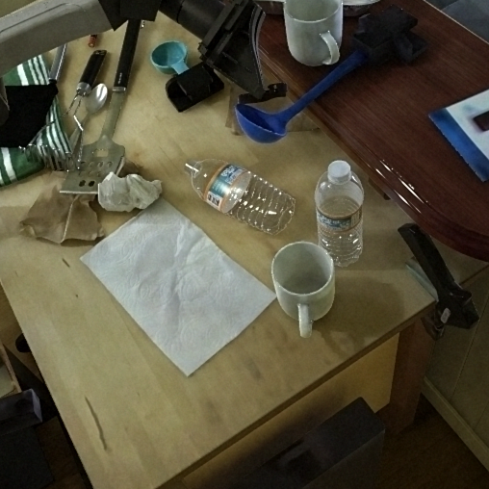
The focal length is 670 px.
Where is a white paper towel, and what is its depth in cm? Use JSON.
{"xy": [191, 284], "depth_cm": 101.4}
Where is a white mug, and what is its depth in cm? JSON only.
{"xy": [315, 18], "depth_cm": 102.5}
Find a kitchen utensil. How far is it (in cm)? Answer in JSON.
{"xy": [91, 76], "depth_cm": 129.6}
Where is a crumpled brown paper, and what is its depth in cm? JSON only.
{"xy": [63, 215], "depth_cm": 112.4}
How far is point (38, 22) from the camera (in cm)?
87.4
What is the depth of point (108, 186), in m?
1.102
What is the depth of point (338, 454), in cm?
119.6
